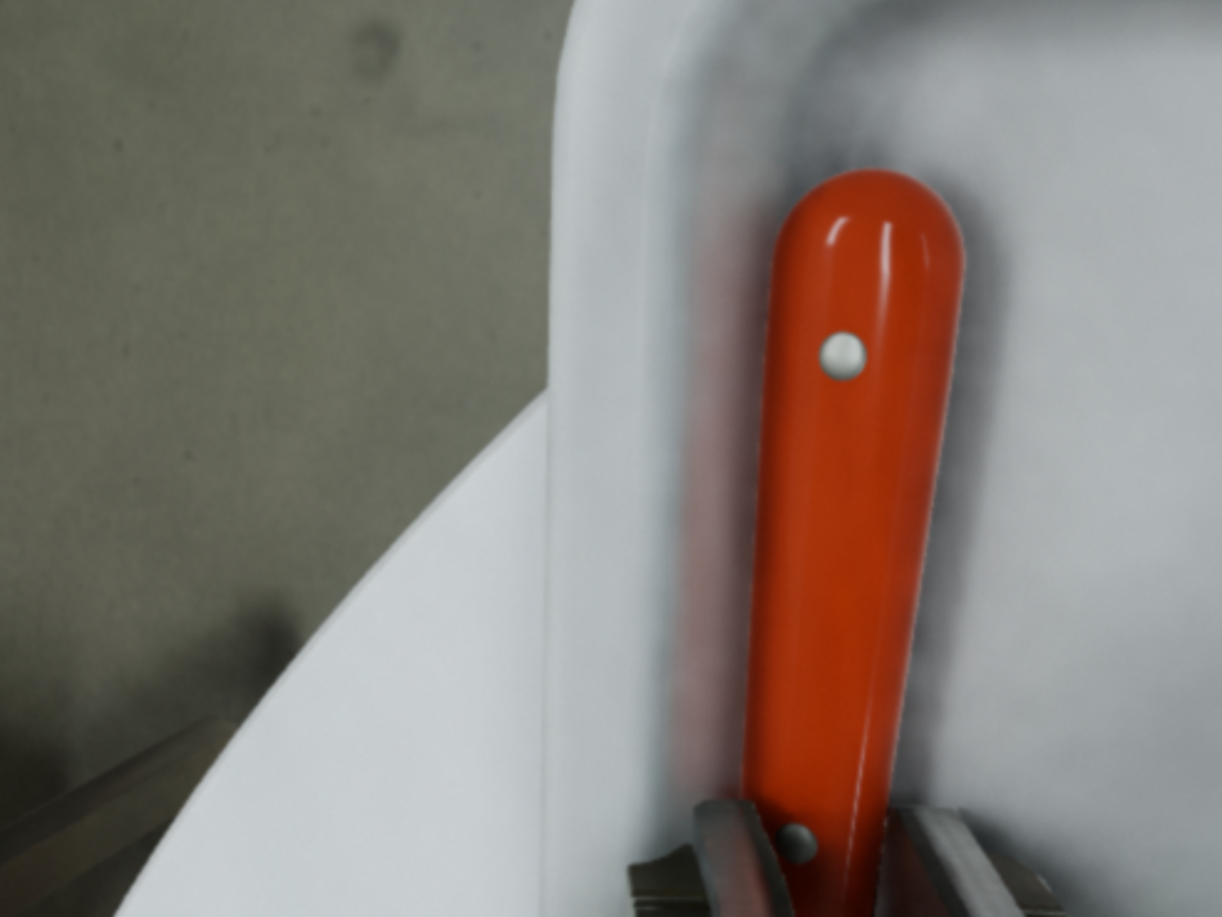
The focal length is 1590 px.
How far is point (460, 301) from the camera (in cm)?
97.7
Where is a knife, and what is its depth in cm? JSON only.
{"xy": [830, 296], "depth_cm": 14.7}
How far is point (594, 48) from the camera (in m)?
0.14
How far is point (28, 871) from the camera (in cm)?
96.7
